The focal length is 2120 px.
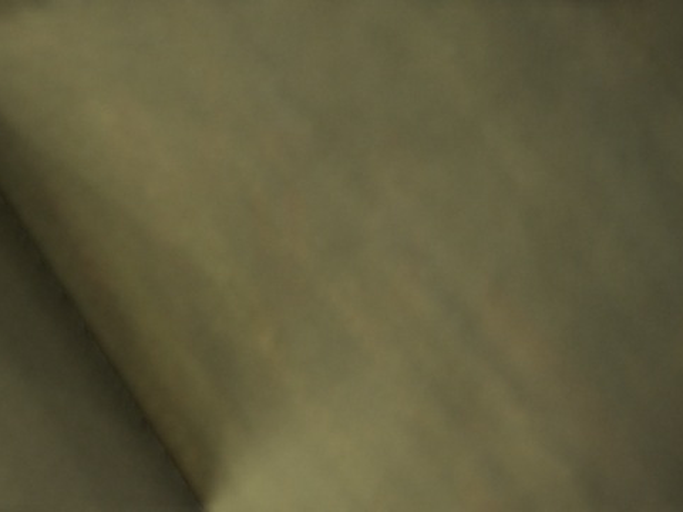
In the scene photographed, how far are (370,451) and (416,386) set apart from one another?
0.032 m

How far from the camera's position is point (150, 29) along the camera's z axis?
10.92 inches

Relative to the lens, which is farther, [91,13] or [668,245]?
[91,13]

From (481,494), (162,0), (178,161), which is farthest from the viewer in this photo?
(178,161)

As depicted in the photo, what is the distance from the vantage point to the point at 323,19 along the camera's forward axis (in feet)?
0.709

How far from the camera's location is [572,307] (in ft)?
0.628

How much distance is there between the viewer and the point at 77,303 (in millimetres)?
417

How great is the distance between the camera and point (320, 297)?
262 millimetres

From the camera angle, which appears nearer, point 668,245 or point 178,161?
point 668,245

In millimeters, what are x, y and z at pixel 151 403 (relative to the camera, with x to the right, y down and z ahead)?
(-35, 27, 394)

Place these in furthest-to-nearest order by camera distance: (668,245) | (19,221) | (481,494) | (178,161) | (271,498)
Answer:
(19,221)
(271,498)
(178,161)
(481,494)
(668,245)

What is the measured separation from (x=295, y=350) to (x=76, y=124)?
78mm

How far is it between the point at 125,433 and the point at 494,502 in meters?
0.179

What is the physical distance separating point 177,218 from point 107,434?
4.14 inches

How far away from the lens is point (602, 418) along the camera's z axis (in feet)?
0.647

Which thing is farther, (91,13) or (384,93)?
(91,13)

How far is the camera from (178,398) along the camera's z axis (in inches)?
14.55

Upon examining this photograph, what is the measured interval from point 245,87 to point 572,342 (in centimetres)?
7.1

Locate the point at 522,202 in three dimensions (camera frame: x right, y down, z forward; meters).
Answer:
(0.016, -0.005, 0.191)

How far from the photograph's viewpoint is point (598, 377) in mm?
193

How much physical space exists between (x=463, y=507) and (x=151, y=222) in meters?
0.096

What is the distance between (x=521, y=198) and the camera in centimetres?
19.1

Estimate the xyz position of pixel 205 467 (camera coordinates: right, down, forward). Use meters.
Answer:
(-0.024, 0.037, 0.375)
